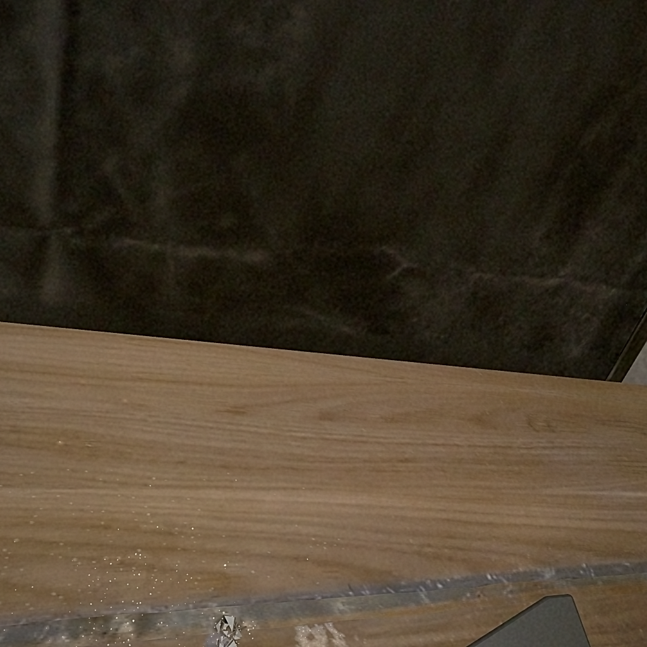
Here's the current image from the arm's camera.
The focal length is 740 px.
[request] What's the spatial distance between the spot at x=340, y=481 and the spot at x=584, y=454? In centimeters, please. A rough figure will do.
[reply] Around 29 centimetres, point to point.
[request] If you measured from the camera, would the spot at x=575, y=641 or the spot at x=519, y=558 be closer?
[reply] the spot at x=575, y=641
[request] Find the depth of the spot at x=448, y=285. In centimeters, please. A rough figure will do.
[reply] Looks like 74 centimetres.
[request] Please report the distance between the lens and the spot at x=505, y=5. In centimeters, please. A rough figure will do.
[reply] 58 centimetres, roughly.
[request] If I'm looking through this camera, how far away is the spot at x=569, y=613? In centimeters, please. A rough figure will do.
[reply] I'd estimate 22 centimetres.
